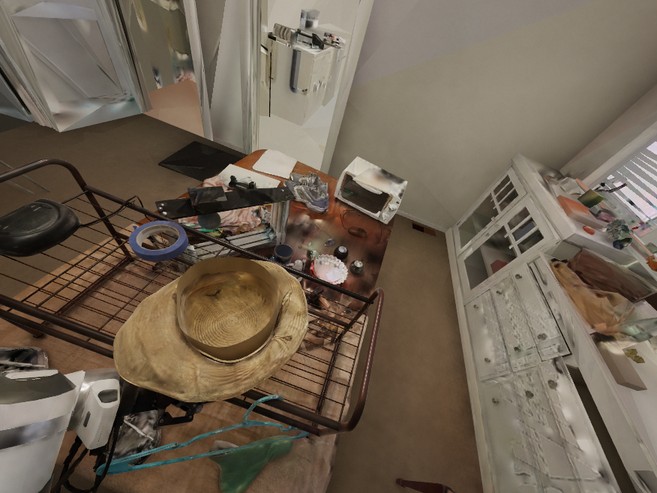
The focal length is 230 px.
Between the blue plastic hanger at (114, 465) and the cupboard door at (523, 254), the more distant from the lens is the cupboard door.
Between the black clock radio at (23, 223) and the spot at pixel (220, 228), the more distant from the lens is the spot at pixel (220, 228).
Between the drawer at (511, 461) and the tan hat at (210, 341), the more distant from the lens is the drawer.
Between the spot at pixel (21, 345) and the spot at pixel (286, 308), the more distant from the lens is the spot at pixel (21, 345).
Between the spot at pixel (95, 440) and the spot at pixel (557, 404), the more distant from the lens is the spot at pixel (557, 404).
Measured point to point, the blue plastic hanger at (114, 465) and the tan hat at (210, 341) are 22.5 cm apart.
The depth of the spot at pixel (284, 258) is 92.8 cm.
The spot at pixel (346, 320) appears at a camera distance of 89.2 cm.
